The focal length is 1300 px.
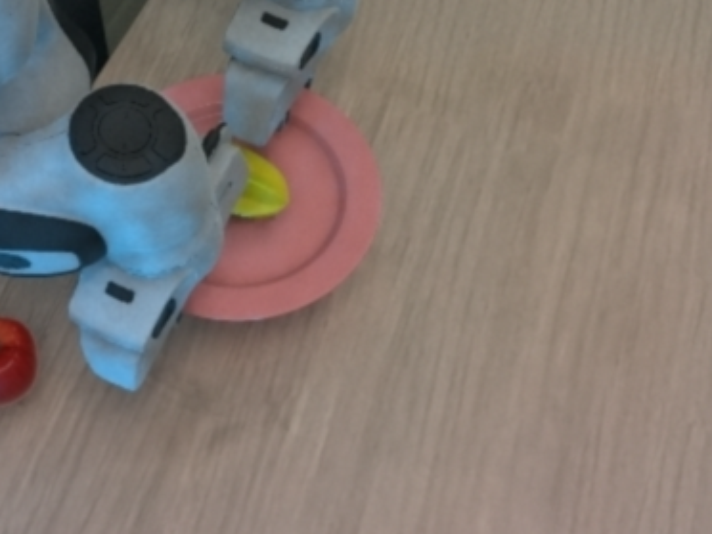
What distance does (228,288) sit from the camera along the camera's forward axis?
105.6cm

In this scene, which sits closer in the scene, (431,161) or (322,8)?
(322,8)

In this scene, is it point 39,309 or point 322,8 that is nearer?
point 322,8

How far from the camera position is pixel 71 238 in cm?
81.3

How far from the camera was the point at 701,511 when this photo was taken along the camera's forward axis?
1106mm

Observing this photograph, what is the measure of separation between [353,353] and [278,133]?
0.206m

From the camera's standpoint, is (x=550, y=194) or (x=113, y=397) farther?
(x=550, y=194)

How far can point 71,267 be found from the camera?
0.845 metres

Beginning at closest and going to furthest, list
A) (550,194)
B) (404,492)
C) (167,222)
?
1. (167,222)
2. (404,492)
3. (550,194)

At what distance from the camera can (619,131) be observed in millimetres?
1283

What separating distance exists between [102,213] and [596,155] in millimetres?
614

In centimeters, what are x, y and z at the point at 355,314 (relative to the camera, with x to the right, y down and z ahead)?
(-0.1, 4.3, 117.2)

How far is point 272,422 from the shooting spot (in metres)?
1.119

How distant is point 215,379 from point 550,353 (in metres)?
0.299

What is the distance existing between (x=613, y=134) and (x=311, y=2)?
0.409m

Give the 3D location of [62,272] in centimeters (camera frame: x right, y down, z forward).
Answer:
(-19.5, 0.4, 85.2)

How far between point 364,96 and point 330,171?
0.183 metres

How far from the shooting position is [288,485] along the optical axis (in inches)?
43.06

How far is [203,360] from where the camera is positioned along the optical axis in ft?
3.746

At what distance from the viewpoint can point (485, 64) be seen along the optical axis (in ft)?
4.304

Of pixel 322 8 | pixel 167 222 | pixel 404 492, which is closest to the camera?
pixel 167 222

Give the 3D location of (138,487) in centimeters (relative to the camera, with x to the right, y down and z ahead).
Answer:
(-18.2, 18.5, 108.5)

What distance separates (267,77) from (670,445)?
0.472 meters
